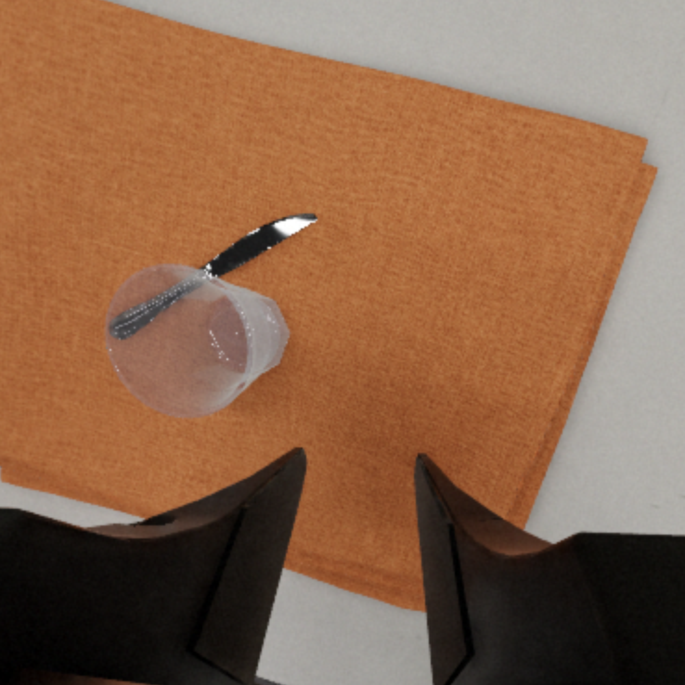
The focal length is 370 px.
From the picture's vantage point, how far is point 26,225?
30.9 cm

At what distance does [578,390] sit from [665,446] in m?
0.082

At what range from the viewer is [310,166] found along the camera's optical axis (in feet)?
0.918

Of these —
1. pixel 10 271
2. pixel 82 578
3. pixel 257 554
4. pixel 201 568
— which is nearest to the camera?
pixel 82 578

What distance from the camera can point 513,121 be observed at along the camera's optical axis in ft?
0.795

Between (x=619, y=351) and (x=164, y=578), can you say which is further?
(x=619, y=351)

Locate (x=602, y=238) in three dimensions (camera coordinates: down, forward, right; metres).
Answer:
(-0.067, 0.239, 0.177)

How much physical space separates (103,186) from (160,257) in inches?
2.41

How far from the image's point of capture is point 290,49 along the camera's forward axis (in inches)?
11.01

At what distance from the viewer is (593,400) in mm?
258

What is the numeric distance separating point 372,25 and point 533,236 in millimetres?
175

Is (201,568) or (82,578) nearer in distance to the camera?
(82,578)

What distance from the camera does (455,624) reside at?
0.067 meters

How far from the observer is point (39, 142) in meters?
0.303

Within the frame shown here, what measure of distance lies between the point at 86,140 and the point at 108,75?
0.151 ft

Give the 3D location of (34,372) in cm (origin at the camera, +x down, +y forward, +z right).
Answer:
(3.0, 32.6, -24.5)

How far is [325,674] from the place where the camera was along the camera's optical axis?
32.6 centimetres
